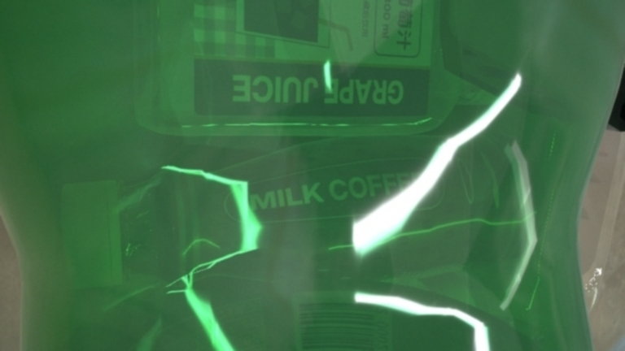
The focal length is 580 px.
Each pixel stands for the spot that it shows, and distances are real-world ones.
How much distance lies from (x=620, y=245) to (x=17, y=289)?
1.071 ft

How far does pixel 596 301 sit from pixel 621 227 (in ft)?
0.156

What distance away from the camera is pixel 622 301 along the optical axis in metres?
0.363

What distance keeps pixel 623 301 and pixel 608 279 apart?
0.076 feet

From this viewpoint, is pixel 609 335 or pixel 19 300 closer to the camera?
pixel 19 300

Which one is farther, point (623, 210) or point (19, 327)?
point (623, 210)

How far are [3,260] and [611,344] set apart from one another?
34.4 cm

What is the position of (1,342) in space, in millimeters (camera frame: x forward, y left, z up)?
(208, 111, -60)

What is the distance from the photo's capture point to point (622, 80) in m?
0.160

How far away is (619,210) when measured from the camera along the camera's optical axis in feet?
1.145

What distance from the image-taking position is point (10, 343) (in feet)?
0.687

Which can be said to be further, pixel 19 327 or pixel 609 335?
pixel 609 335

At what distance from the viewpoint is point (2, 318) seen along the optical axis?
0.207 meters

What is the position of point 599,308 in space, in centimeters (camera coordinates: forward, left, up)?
(35.4, -17.4, -8.1)

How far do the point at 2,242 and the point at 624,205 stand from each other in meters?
0.330

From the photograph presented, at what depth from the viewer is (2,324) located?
0.680 ft

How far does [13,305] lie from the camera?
20.8 cm

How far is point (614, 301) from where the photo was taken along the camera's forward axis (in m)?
0.359

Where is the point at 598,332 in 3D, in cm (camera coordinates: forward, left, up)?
(35.7, -17.5, -9.6)

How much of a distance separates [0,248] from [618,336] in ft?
1.152

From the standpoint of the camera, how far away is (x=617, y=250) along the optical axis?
0.353 m
